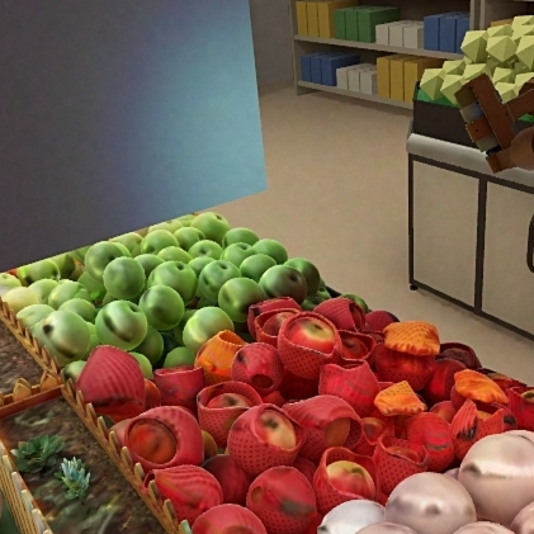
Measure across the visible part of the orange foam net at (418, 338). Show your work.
Physical size ≈ 7.8 cm
Endpoints: (384, 338), (438, 338)
Apparent size = 438 - 384 = 54 px
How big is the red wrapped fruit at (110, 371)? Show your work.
Physical size ≈ 9.1 cm
Endpoints: (110, 346), (110, 416)
Apparent size = 416 - 346 = 70 px
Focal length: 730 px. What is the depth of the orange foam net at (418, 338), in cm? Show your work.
Distance = focal length · physical size / apparent size = 730 · 7.8 / 54 = 105.4 cm
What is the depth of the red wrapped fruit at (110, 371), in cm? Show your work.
Distance = focal length · physical size / apparent size = 730 · 9.1 / 70 = 94.9 cm
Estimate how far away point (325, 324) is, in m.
1.030
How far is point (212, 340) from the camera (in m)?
1.087
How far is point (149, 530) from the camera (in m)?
0.731
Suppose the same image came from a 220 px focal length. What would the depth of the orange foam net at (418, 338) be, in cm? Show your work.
Distance = focal length · physical size / apparent size = 220 · 7.8 / 54 = 31.8 cm
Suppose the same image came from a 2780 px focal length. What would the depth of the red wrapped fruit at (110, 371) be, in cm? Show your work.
Distance = focal length · physical size / apparent size = 2780 · 9.1 / 70 = 361.4 cm
